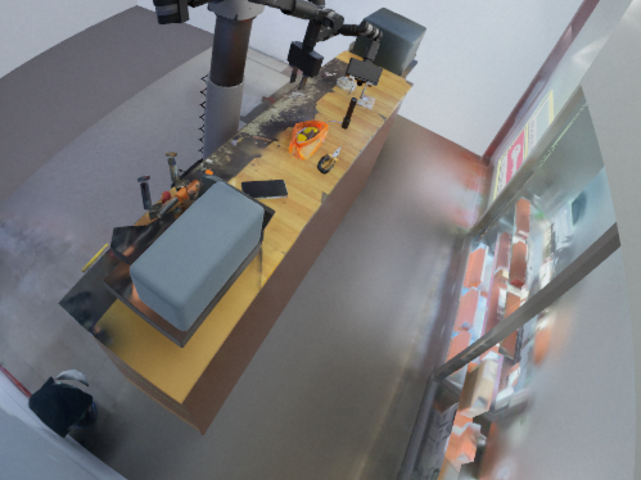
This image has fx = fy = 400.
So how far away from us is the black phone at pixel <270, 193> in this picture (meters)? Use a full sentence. The black phone at pixel <270, 193> sits 1.33 meters from the camera.
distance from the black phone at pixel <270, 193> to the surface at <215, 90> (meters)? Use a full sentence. The straight-line distance between the black phone at pixel <270, 193> and the surface at <215, 90> is 0.68 meters.
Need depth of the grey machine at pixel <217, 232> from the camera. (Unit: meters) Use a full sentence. The grey machine at pixel <217, 232> is at a depth of 0.95 meters.
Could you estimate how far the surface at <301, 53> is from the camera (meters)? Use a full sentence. The range from the camera to the surface at <301, 53> is 1.29 meters.
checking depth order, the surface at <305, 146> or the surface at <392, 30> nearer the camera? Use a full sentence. Of the surface at <305, 146> and the surface at <392, 30>, the lower depth value goes to the surface at <305, 146>.
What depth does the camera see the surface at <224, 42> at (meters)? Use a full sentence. The estimated depth of the surface at <224, 42> from the camera is 1.48 meters.
